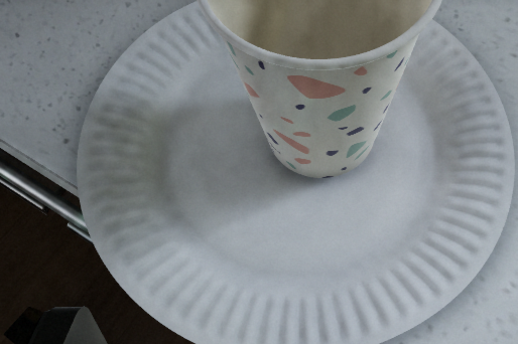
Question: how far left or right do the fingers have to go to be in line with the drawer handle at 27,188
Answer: left: 20.6 cm

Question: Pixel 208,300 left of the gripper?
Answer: yes

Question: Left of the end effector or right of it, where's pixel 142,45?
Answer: left

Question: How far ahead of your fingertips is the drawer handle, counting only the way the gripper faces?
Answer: ~18.7 cm

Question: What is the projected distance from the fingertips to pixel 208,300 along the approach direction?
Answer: ~6.6 cm

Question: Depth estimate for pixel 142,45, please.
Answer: ~27.8 cm

